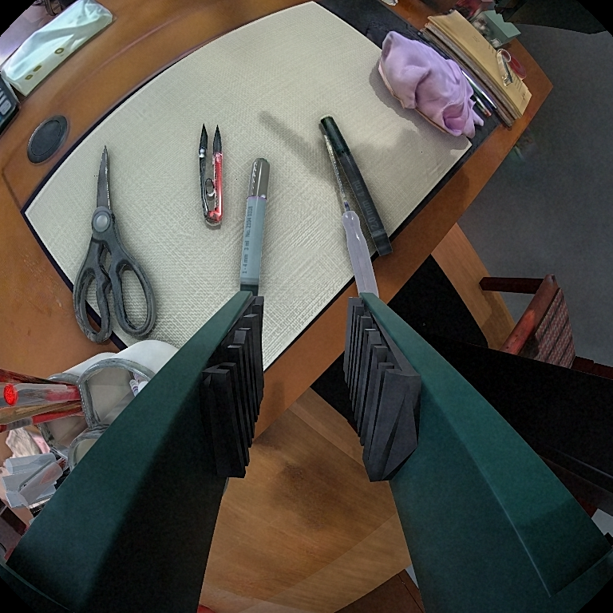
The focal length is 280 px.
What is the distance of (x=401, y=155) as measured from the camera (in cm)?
26.2

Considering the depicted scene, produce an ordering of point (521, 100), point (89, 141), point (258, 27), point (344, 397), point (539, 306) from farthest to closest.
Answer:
point (539, 306), point (344, 397), point (521, 100), point (258, 27), point (89, 141)

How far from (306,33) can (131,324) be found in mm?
379

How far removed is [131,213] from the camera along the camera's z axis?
21.1 centimetres

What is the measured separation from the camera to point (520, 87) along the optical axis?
264 mm

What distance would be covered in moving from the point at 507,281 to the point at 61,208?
1395 mm

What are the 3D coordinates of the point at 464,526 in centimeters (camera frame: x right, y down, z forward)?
(1.6, 2.2, 1.9)

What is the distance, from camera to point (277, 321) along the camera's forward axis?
0.246 metres

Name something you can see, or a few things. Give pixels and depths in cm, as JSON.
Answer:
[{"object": "grey marker", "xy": [250, 263], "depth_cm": 22.0}, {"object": "purple cloth", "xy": [405, 81], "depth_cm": 21.7}, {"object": "notebook", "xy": [482, 49], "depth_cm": 24.5}, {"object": "black marker", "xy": [330, 128], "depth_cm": 23.0}, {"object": "dark grey scissors", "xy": [104, 239], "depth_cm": 19.7}]

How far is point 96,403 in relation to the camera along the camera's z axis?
0.483ft

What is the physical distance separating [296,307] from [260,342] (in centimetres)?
18.1

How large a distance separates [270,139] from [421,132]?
0.577 ft

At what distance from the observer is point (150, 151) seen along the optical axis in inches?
8.22

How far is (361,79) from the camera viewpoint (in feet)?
0.809

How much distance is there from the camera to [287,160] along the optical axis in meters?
0.237

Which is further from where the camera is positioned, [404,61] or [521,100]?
[521,100]

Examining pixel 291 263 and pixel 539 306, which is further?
pixel 539 306

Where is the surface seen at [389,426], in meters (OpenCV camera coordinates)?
(0.012, 0.018, 0.038)
